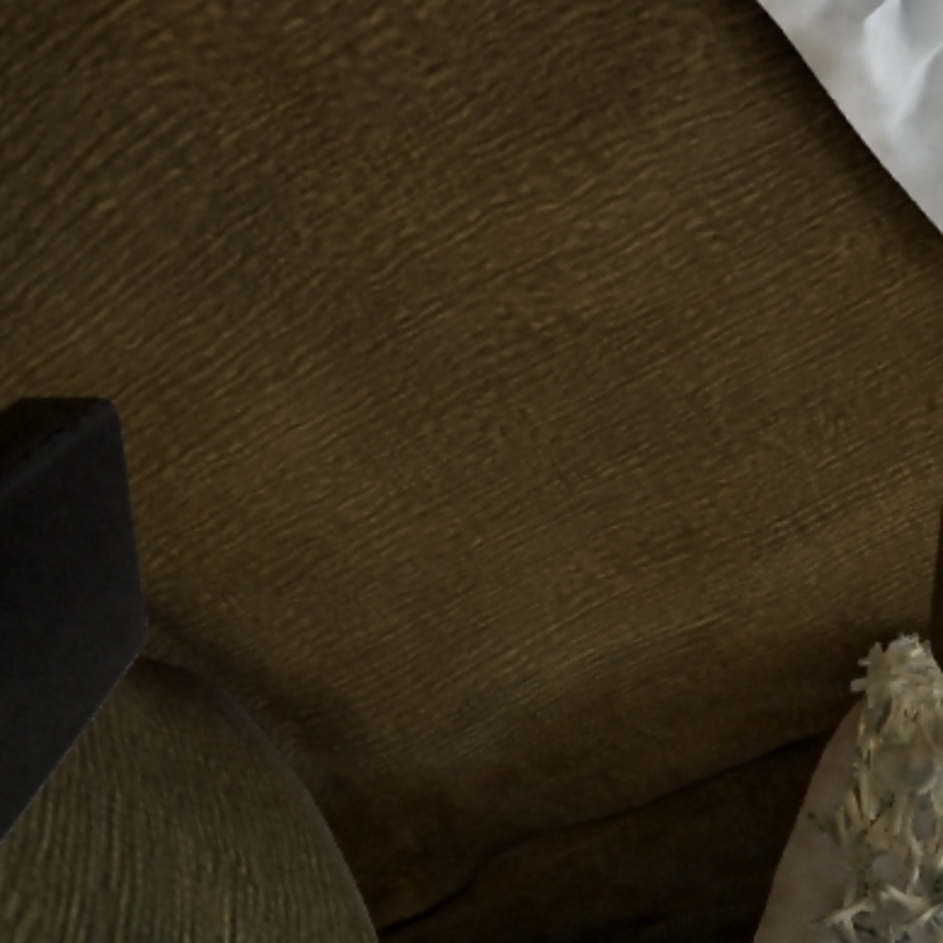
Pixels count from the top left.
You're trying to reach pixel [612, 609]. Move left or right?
right

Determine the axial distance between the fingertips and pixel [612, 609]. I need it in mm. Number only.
220

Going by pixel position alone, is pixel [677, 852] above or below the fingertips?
below

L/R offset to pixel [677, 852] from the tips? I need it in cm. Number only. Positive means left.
-3.8

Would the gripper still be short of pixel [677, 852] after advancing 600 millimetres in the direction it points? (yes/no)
no

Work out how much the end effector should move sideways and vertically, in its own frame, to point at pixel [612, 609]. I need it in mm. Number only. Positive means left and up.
[-10, -124]

